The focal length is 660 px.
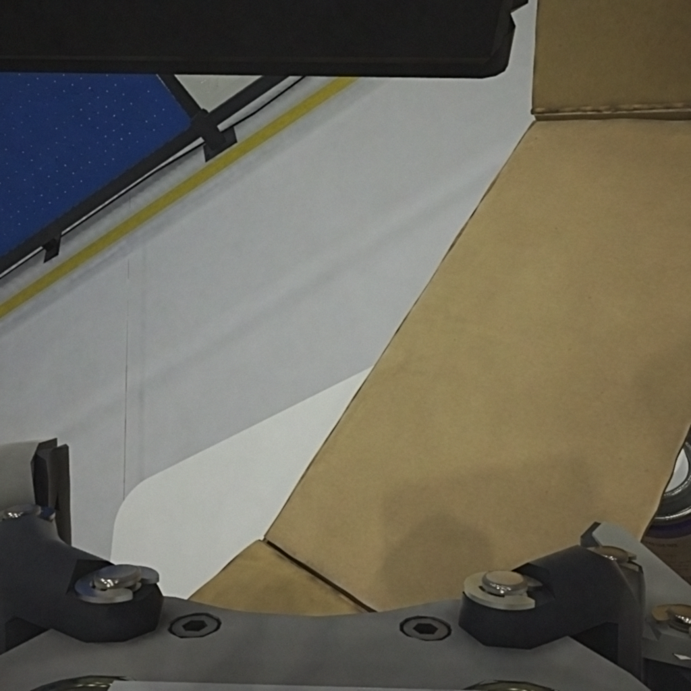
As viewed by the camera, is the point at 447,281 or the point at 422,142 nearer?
the point at 447,281

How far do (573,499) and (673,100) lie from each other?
177 millimetres

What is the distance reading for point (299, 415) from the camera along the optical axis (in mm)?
510

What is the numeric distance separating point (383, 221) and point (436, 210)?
0.14m

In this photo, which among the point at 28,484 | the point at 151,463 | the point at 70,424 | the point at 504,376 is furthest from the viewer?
the point at 70,424

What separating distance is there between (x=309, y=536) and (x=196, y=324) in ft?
5.14

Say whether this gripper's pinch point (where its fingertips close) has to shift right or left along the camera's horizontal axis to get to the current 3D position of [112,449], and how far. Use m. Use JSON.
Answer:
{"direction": "left", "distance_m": 0.566}

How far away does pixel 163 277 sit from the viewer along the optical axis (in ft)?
6.55

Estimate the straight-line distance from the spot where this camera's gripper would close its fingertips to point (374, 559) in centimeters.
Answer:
7.1

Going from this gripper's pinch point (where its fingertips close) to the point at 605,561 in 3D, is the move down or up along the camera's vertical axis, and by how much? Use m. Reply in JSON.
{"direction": "up", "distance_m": 0.020}

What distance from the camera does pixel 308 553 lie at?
23.6 cm

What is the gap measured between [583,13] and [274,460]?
34.9 centimetres

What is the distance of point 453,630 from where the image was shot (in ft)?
0.24

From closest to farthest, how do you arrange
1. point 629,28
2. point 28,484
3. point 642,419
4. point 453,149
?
1. point 28,484
2. point 642,419
3. point 629,28
4. point 453,149

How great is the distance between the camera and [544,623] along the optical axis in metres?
0.07

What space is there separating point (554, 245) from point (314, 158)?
5.863 feet

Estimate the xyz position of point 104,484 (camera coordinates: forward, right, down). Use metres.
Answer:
(1.547, -0.568, 0.326)

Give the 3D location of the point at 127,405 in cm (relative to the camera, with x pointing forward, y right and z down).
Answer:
(169.2, -56.2, 15.4)

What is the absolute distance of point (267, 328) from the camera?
158.9 cm

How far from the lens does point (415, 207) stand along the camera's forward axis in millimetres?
1583

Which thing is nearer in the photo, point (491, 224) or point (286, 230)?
point (491, 224)

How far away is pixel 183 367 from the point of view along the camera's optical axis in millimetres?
1668

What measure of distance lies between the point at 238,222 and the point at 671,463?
1862mm

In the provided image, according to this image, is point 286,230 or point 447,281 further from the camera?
point 286,230

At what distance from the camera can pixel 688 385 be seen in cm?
20.8

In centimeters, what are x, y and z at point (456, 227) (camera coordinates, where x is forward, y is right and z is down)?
(146.6, 24.8, -26.3)

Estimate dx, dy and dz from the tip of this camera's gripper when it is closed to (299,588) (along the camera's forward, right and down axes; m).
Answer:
(0.064, -0.010, 0.036)
